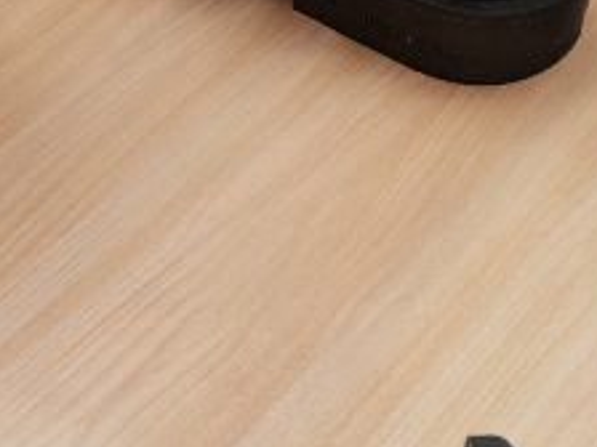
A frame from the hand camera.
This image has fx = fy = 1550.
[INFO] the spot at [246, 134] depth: 51.0 cm
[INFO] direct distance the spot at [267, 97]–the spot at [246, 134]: 2.0 cm
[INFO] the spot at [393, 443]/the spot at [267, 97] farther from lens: the spot at [267, 97]
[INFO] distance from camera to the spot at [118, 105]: 51.9 cm
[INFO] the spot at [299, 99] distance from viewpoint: 52.3 cm
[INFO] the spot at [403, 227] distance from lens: 48.2 cm
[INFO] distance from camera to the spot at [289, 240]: 47.6 cm
